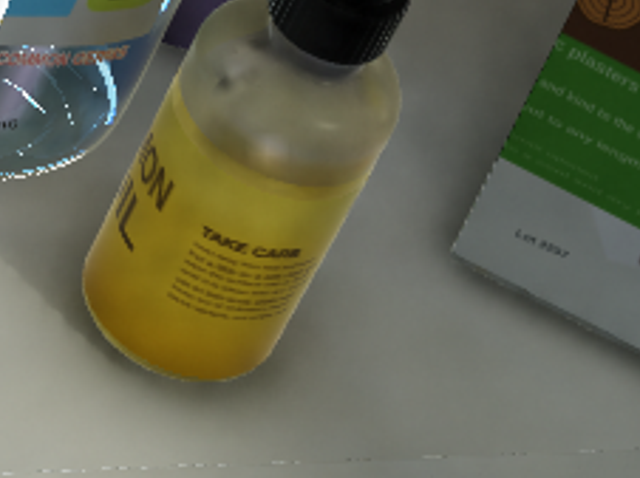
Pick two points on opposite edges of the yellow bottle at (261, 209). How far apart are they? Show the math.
True span ≈ 4.6 cm
Edges: (141, 146), (330, 245)
Span in the image = √((330 - 141)² + (245 - 146)²) = 213 px
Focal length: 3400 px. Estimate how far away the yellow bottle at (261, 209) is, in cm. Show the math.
Distance from the camera = focal length × true span / span in the image = 3400 × 4.6 / 213 = 73.4 cm
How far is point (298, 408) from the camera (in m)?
0.763
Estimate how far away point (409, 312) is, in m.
0.798
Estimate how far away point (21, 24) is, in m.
0.733
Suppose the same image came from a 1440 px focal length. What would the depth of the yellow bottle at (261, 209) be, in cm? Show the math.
Distance from the camera = focal length × true span / span in the image = 1440 × 4.6 / 213 = 31.1 cm
